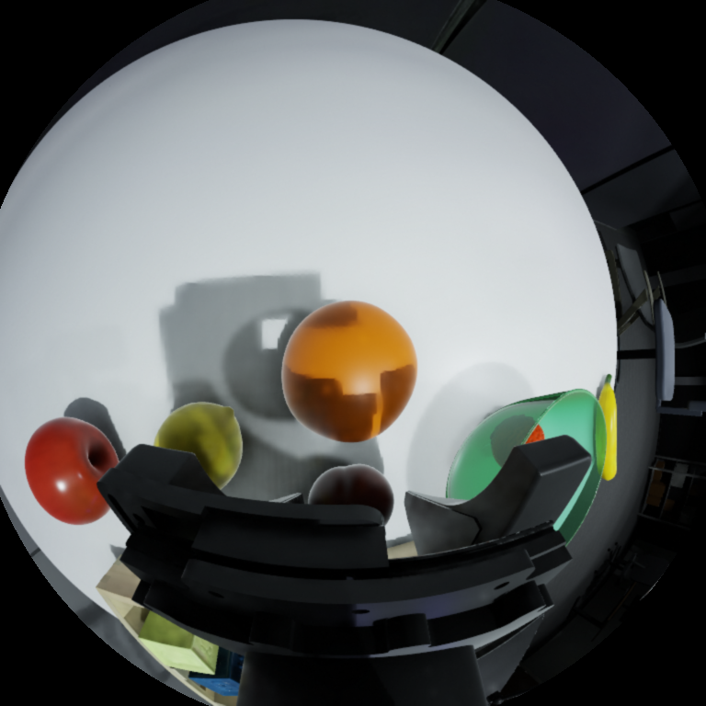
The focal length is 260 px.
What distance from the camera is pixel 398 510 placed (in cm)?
17.8

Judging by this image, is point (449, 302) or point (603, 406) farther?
point (603, 406)

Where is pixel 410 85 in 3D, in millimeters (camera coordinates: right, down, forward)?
(75, -350, 209)

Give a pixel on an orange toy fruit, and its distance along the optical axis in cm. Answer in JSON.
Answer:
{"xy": [370, 353], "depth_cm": 10.8}

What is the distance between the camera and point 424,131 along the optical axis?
20.4 cm

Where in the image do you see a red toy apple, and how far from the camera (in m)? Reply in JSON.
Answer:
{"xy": [78, 461], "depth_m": 0.080}

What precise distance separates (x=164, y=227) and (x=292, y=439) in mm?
185

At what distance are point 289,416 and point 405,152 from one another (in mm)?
253

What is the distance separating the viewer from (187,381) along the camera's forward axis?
0.491 ft

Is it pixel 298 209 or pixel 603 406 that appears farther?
pixel 603 406

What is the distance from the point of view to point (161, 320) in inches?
5.76

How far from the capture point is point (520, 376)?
0.211 meters

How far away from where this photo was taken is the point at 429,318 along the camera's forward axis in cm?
19.0

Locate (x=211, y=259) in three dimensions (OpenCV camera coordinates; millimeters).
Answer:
(-98, -65, 156)

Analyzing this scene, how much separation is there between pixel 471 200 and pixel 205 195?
237 mm

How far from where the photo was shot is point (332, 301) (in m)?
0.174

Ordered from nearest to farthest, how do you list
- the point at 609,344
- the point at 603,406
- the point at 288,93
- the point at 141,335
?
the point at 141,335
the point at 288,93
the point at 603,406
the point at 609,344

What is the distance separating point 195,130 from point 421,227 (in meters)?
0.234

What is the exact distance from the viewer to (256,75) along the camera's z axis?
0.164 metres
